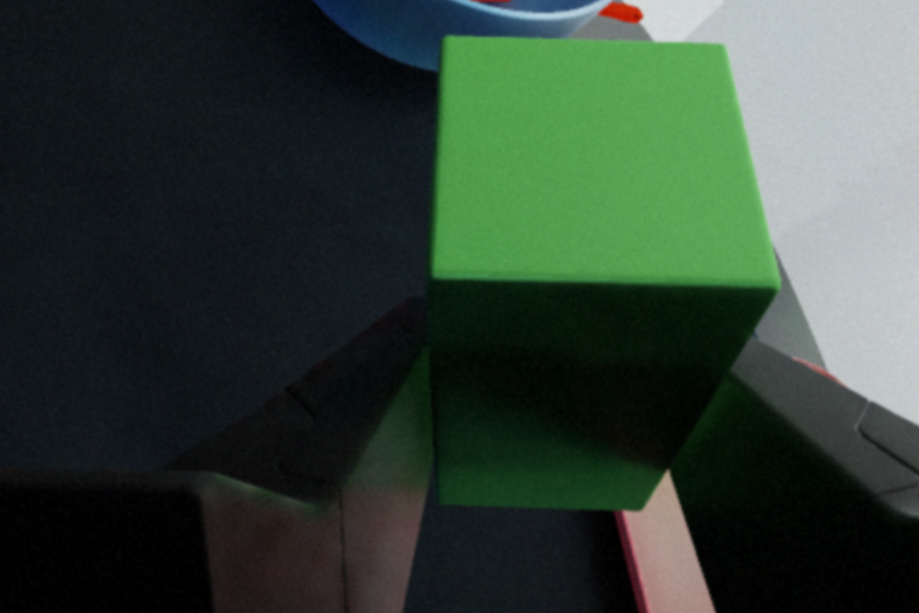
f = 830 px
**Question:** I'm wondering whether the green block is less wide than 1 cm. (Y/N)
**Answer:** N.

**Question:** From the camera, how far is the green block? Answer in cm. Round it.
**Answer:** Approximately 7 cm.

